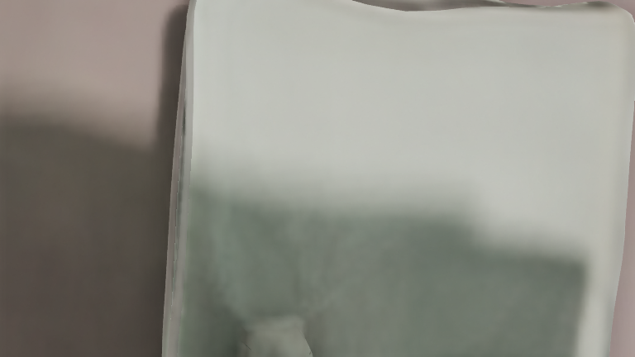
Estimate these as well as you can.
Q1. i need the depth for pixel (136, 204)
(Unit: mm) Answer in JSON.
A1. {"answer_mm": 150}

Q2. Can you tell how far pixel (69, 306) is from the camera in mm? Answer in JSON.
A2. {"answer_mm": 150}

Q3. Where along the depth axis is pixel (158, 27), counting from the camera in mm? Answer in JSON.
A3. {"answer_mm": 145}

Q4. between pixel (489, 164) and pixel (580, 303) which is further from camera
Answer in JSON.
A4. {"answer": "pixel (580, 303)"}

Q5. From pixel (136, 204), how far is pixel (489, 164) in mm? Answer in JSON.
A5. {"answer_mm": 86}

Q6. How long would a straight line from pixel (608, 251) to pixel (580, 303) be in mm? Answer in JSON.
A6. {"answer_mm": 15}

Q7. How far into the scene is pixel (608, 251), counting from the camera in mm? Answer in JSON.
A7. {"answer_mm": 144}

